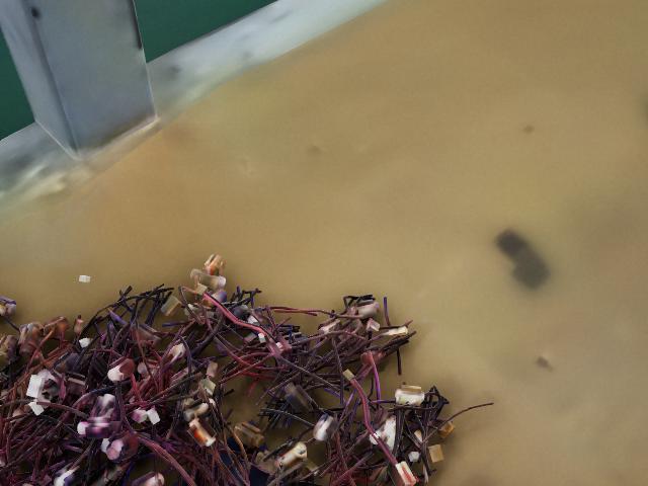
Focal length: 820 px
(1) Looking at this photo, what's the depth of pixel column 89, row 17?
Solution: 32.8 centimeters.
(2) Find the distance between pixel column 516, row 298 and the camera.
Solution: 33.8 centimeters.
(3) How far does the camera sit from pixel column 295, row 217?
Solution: 36.0 centimeters.
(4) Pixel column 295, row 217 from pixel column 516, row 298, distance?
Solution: 10.1 centimeters.
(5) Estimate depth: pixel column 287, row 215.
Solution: 36.1 centimeters.
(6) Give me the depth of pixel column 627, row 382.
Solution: 31.6 centimeters.
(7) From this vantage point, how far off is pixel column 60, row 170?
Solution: 37.4 centimeters.
